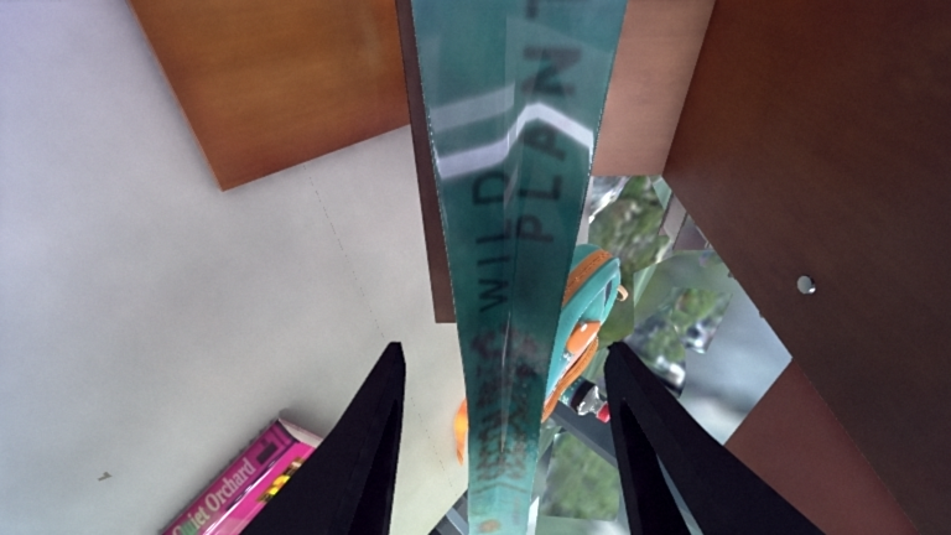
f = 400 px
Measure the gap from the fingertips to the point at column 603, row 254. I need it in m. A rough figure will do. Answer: Estimated at 0.42 m.
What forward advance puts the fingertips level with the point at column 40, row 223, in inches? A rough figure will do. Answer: 4 in more.
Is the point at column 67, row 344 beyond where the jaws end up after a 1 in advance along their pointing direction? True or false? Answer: true
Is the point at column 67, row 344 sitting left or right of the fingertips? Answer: Confirmed: left.
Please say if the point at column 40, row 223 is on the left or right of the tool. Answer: The point at column 40, row 223? left.
